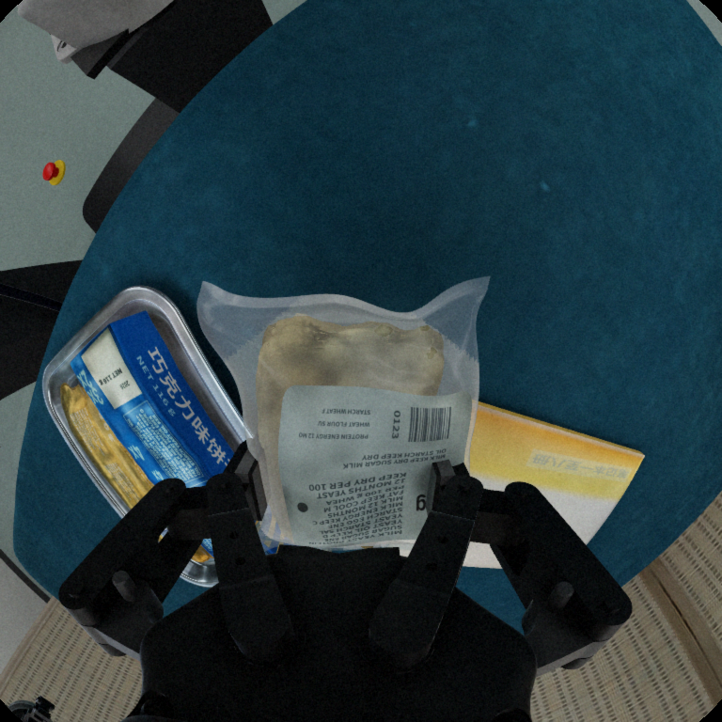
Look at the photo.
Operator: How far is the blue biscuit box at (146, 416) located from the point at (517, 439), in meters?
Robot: 0.244 m.
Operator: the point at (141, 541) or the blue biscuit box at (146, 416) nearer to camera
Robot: The point at (141, 541).
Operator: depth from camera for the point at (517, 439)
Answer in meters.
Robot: 0.218 m.
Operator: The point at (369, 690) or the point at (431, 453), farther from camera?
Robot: The point at (431, 453).
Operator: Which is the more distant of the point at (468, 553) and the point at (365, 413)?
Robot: The point at (468, 553).
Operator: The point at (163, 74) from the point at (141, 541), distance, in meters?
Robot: 0.358 m.
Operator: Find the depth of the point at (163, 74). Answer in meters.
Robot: 0.196 m.
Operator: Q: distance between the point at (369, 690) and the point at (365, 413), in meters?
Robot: 0.077 m.
